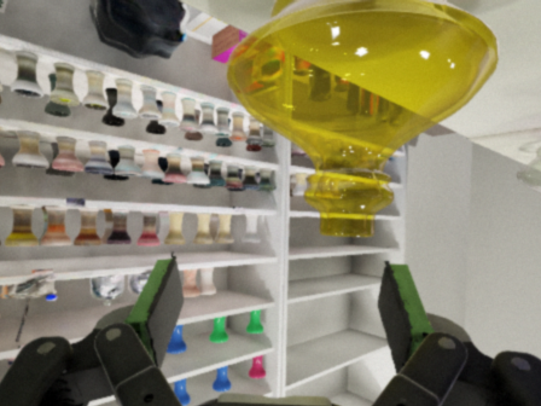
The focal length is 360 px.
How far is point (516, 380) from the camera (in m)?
0.095
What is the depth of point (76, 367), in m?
0.107
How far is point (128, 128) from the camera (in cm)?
113.9
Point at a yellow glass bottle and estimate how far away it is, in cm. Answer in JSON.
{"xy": [417, 57], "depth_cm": 15.0}
